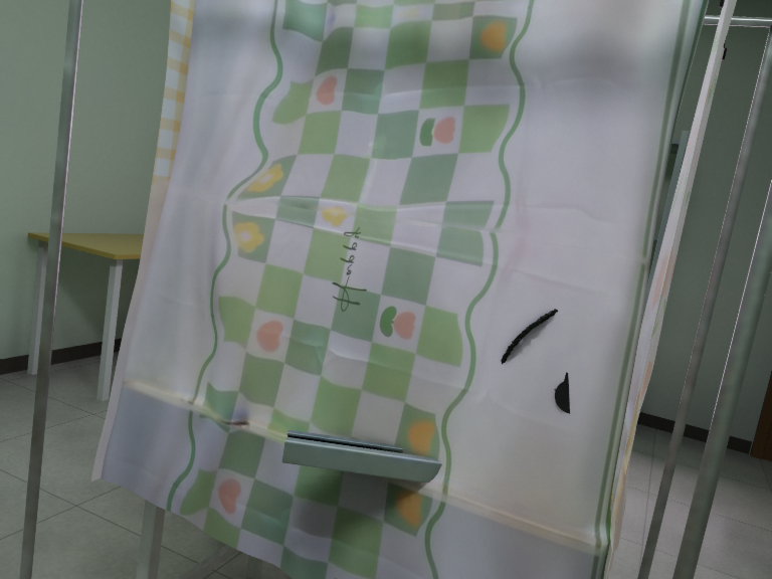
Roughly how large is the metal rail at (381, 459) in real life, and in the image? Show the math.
Physical size ≈ 27.5 cm
Edges: (284, 446), (440, 468)
Size in pixels = √((440 − 284)² + (468 − 446)²) = 158 px
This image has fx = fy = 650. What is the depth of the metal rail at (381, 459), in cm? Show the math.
Distance = focal length × physical size / size in pixels = 650 × 27.5 / 158 = 113.1 cm
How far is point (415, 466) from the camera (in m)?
1.138
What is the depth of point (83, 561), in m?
1.949
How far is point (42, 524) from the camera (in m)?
2.101
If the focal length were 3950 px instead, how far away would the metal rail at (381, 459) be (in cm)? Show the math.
Distance = focal length × physical size / size in pixels = 3950 × 27.5 / 158 = 687.5 cm
